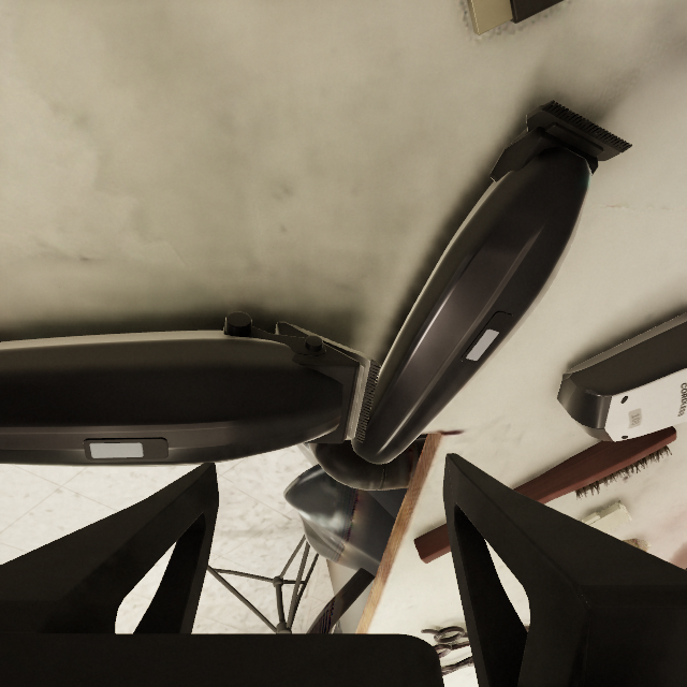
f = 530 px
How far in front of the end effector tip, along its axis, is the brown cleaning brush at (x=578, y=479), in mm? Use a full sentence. The forward offset of the brown cleaning brush at (x=578, y=479) from the gripper's fingertips along the gripper's pointing direction is 135 millimetres.
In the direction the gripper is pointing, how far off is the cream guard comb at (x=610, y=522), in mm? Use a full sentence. For the fingertips to be even with the cream guard comb at (x=610, y=522), the arm must advance 178 millimetres.
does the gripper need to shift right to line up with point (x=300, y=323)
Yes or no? no
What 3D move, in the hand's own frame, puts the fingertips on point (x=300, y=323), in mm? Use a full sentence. The hand-frame displacement from the fingertips to point (x=300, y=323) is 14 millimetres to the left, 15 millimetres up and 81 millimetres forward.
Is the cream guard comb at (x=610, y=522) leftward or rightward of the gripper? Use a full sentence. To reach the cream guard comb at (x=610, y=522), the hand has to go right.
